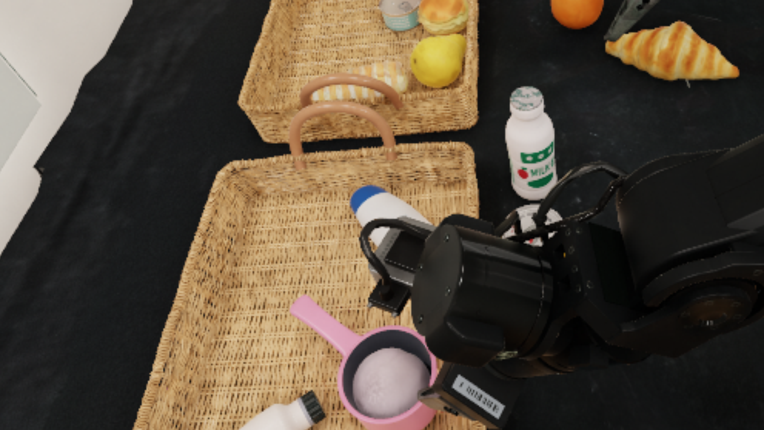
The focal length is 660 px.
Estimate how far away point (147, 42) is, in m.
1.029
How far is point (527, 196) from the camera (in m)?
0.718
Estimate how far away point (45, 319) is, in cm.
71.2
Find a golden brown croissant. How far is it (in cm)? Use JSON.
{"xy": [692, 60], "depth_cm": 79.6}
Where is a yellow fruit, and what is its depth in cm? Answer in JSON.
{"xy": [442, 56], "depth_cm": 80.4}
